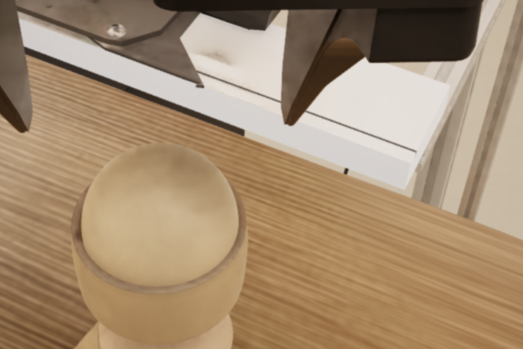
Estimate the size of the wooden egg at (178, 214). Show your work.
Physical span ≈ 4.0 cm
Endpoints: (81, 214), (237, 214)
Span in pixels = 237 − 81 = 156 px
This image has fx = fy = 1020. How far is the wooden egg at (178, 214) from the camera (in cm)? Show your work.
Depth = focal length × physical span / span in pixels = 1020 × 4.0 / 156 = 26.2 cm
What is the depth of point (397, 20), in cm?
18.6
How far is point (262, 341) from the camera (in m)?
0.403
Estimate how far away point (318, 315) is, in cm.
41.2
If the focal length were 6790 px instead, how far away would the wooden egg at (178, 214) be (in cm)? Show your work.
Depth = focal length × physical span / span in pixels = 6790 × 4.0 / 156 = 174.1 cm
